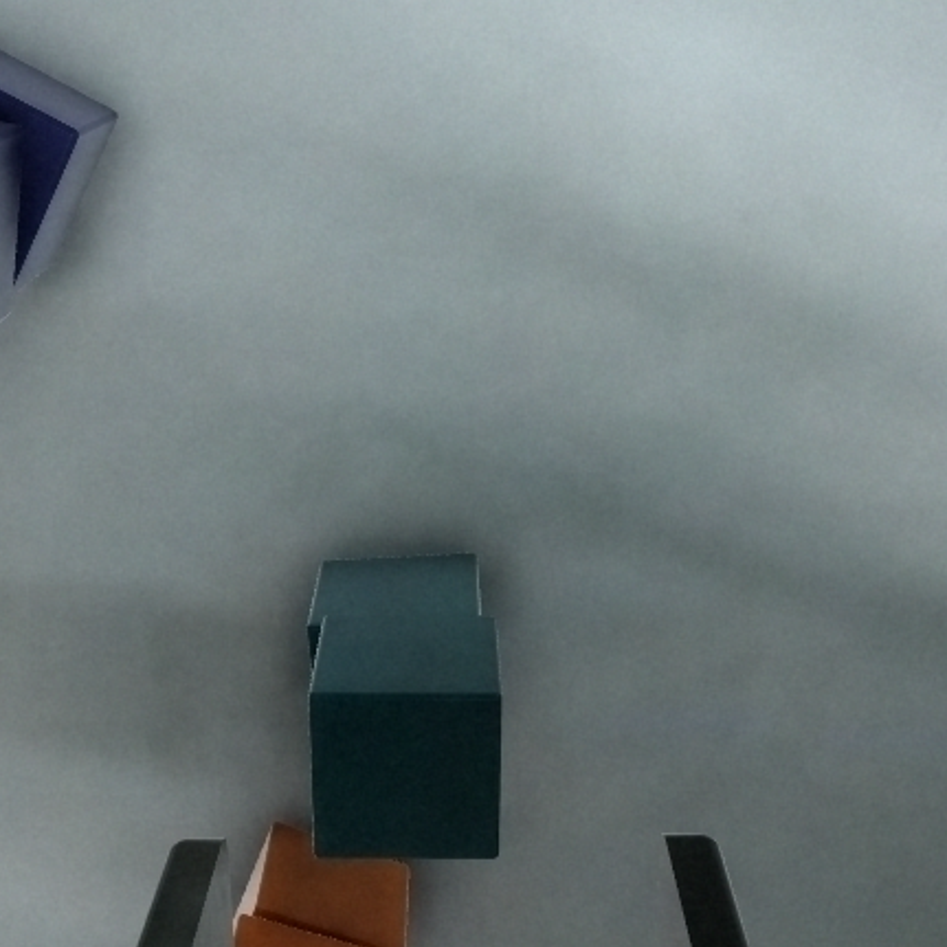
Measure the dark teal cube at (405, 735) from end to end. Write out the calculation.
True span ~ 3.4 cm
Edges: (405, 615), (405, 859)
Span in the image = 859 - 615 = 244 px
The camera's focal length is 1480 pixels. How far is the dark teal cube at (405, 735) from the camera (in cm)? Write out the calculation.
Depth = focal length * true span / span in the image = 1480 * 3.4 / 244 = 20.6 cm
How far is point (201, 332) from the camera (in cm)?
22.7
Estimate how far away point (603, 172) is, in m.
0.219
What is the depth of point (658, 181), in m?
0.220
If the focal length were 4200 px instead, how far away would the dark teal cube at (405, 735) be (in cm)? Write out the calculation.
Depth = focal length * true span / span in the image = 4200 * 3.4 / 244 = 58.5 cm
